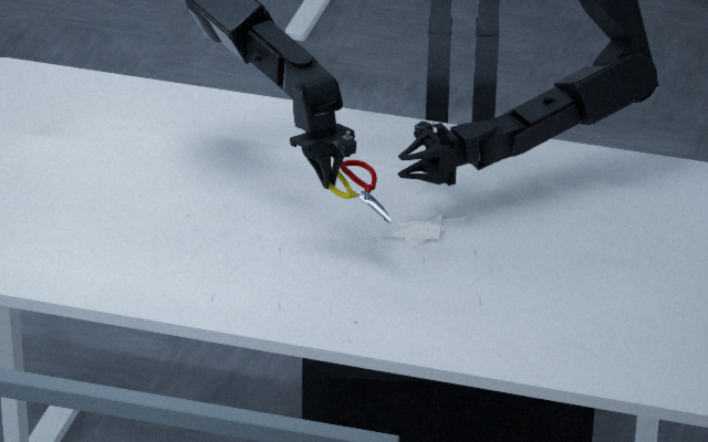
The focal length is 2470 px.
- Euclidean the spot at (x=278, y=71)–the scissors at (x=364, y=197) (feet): 0.9
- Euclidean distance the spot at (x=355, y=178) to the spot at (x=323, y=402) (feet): 2.5
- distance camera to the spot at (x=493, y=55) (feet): 16.1
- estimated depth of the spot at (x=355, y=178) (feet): 14.6
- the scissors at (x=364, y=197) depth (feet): 14.5
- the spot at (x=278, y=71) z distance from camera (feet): 14.5
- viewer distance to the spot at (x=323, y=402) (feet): 16.7
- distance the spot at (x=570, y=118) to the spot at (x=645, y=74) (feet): 0.5
